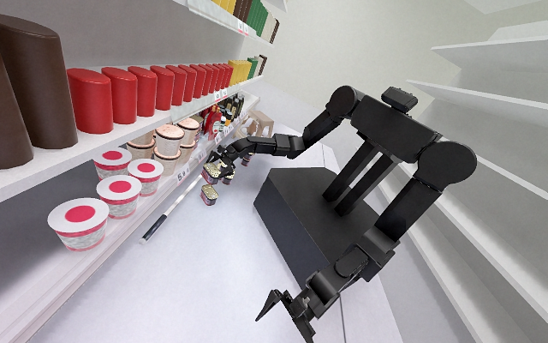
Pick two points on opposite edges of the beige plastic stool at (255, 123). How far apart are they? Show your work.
True span ≈ 28.0 cm
Edge pixels: (239, 124), (273, 123)
Span in the image = √((273 − 239)² + (124 − 123)²) = 34 px
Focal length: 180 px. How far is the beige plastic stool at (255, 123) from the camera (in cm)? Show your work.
Distance from the camera = focal length × true span / span in the image = 180 × 28.0 / 34 = 148.2 cm
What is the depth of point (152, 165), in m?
0.659
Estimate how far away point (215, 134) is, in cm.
115.9
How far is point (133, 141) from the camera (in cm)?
69.8
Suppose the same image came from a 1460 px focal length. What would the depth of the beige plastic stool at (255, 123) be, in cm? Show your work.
Distance from the camera = focal length × true span / span in the image = 1460 × 28.0 / 34 = 1202.4 cm
